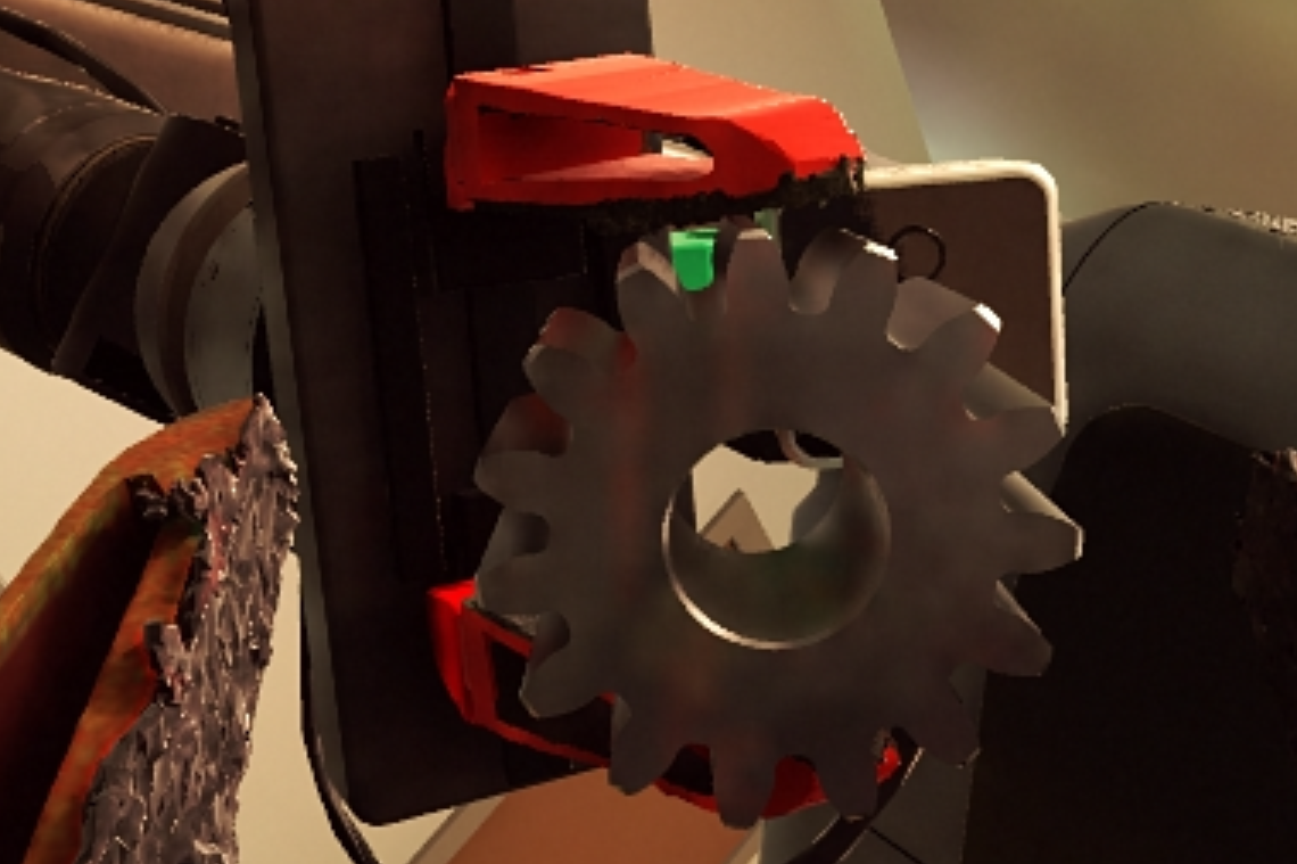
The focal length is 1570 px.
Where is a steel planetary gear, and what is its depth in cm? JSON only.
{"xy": [909, 616], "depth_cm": 10.9}
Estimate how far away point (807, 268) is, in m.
0.12
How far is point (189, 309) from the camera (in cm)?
25.1
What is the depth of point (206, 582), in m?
0.07
